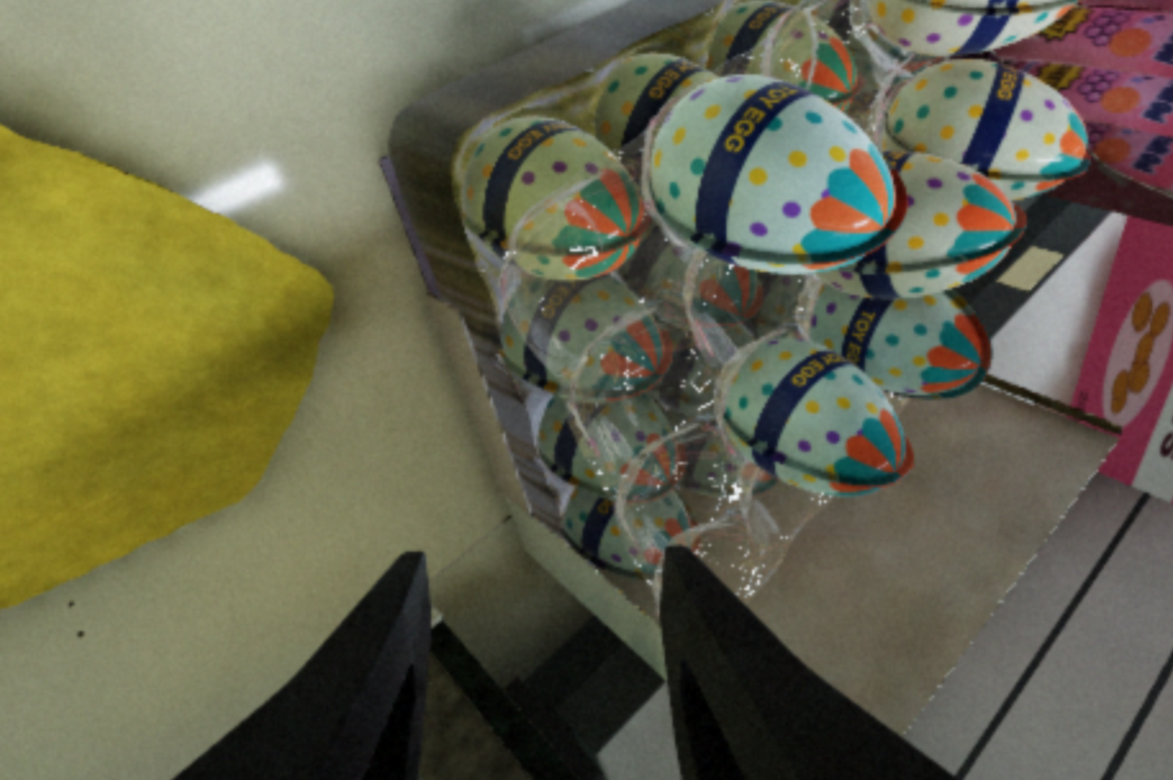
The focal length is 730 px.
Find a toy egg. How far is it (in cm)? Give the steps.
Position in the image: (802, 406)
Opposite edges: (792, 484), (852, 364)
Span in pixels = sqrt((852 - 792)**2 + (484 - 364)**2) = 134 px
Physical span ~ 4.5 cm
Depth = focal length * physical span / span in pixels = 730 * 4.5 / 134 = 24.5 cm
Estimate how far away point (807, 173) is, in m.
0.168
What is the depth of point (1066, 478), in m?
0.333
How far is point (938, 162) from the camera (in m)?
0.224
